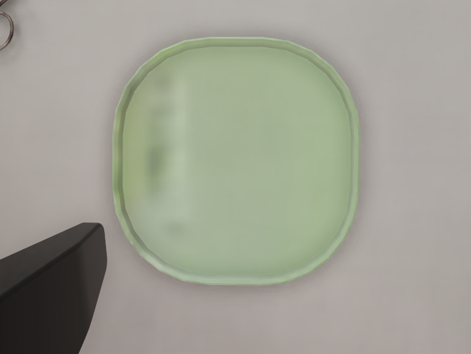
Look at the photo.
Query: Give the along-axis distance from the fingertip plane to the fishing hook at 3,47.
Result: 0.052 metres
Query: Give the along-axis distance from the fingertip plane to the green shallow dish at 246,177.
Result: 0.040 metres
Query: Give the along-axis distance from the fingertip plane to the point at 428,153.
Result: 0.045 metres
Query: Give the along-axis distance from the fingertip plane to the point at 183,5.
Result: 0.058 metres
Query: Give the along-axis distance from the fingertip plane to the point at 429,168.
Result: 0.044 metres
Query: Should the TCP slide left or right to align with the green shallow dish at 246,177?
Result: left
